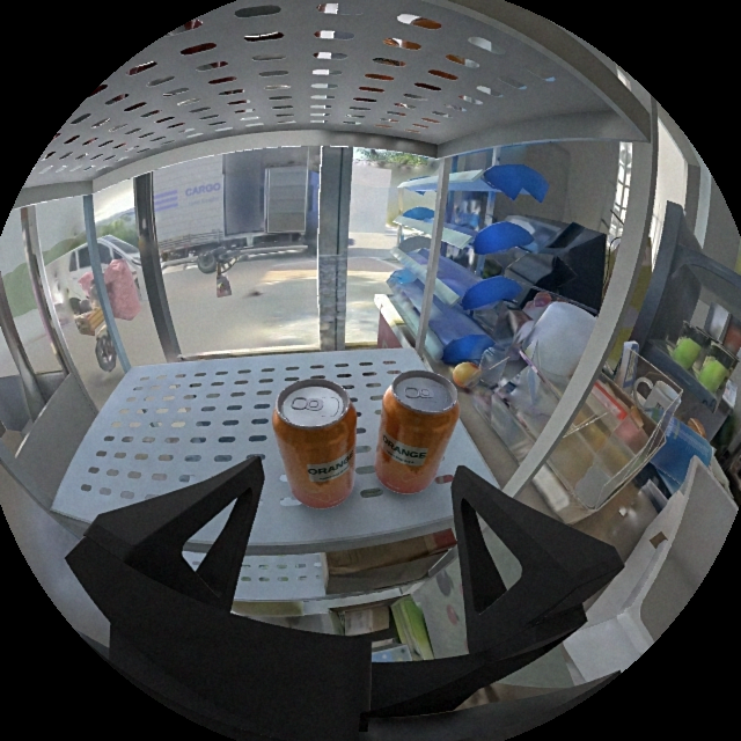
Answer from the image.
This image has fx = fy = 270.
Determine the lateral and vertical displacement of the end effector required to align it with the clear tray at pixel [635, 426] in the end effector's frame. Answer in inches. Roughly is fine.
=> Right 12 inches; down 2 inches.
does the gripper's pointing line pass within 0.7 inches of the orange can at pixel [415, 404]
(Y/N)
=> N.
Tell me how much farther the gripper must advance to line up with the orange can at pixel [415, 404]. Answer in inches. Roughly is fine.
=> 4 inches.
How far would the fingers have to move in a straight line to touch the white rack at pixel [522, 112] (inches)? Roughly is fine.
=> 12 inches.
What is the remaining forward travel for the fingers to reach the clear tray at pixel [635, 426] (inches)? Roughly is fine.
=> 3 inches.
